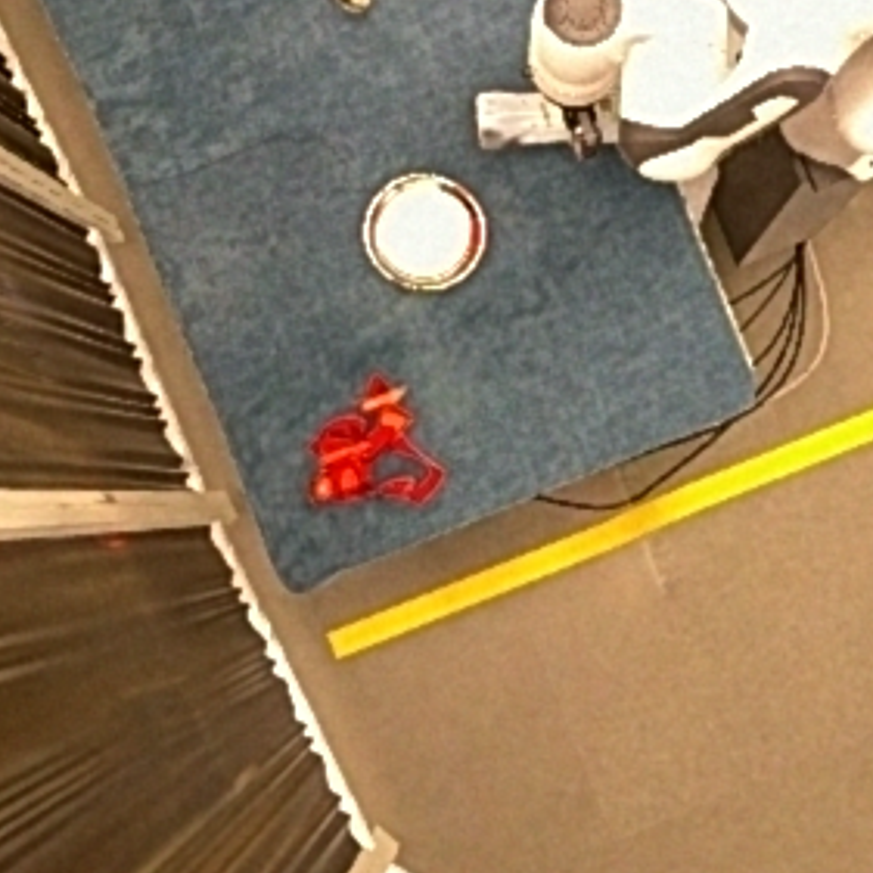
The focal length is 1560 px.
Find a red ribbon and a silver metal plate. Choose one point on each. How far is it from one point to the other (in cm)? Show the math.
Red ribbon: at (343, 467), depth ~ 173.9 cm
Silver metal plate: at (436, 212), depth ~ 179.4 cm
Offset across the image ~ 30.8 cm
Depth offset = 179.4 - 173.9 = 5.5 cm
Total distance = sqrt(offset across the image**2 + depth offset**2) = sqrt(30.8**2 + 5.5**2) = 31.3 cm
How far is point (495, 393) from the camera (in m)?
1.794
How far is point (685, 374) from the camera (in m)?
1.805
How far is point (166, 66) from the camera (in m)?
1.784
